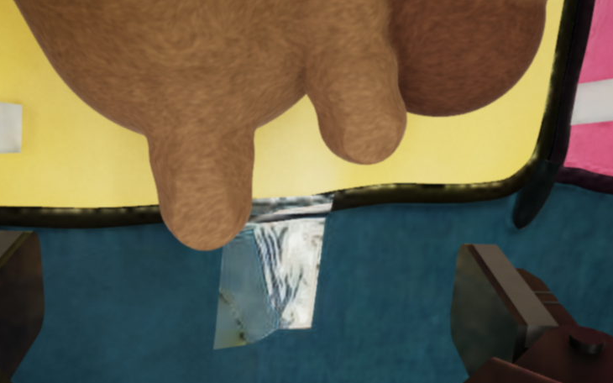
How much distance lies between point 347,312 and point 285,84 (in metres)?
0.181

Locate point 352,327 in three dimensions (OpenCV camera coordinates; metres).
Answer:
(0.025, 0.075, 0.396)

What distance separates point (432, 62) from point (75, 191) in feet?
0.604

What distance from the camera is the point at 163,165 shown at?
0.788 ft

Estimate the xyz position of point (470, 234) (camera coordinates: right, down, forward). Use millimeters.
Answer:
(90, 24, 394)

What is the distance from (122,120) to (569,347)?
0.609 ft

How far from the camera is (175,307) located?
37.0 cm

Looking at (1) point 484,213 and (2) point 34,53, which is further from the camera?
(1) point 484,213

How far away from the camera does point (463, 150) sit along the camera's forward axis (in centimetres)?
37.5

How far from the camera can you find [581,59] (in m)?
0.372

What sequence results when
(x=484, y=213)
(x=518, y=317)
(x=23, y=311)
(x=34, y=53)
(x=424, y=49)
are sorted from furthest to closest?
(x=484, y=213) → (x=34, y=53) → (x=424, y=49) → (x=23, y=311) → (x=518, y=317)

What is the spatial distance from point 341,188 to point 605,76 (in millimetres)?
152

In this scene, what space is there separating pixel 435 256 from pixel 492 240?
34mm

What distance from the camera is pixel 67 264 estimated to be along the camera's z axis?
1.153ft

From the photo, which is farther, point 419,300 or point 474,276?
point 419,300

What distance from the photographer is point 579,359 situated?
0.334ft

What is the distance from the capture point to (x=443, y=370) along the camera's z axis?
1.369 ft

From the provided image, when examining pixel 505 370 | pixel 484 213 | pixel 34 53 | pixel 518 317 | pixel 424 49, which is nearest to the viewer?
pixel 505 370

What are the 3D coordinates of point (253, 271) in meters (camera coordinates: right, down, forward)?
(-0.028, 0.042, 0.373)

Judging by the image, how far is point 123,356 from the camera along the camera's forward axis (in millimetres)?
372

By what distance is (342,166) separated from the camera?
36.3 centimetres

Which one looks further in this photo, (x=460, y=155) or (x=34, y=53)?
(x=460, y=155)

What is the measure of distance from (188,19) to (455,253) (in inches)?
9.16
